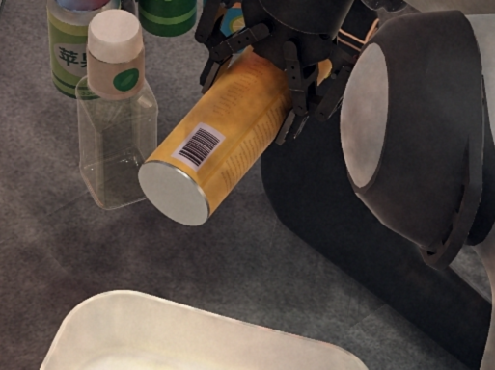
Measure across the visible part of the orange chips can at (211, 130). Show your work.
Actual span: about 6.6 cm
Edge pixels: (189, 112), (252, 164)
Span in pixels = sqrt((252 - 189)^2 + (164 - 112)^2) = 82 px
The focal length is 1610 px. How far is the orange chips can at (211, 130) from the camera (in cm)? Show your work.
Depth = focal length * actual span / span in pixels = 1610 * 6.6 / 82 = 129.6 cm
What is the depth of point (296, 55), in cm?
127.1
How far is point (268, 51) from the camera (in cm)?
129.3
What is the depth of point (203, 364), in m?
1.298
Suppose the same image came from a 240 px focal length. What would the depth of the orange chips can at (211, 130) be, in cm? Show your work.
Depth = focal length * actual span / span in pixels = 240 * 6.6 / 82 = 19.3 cm
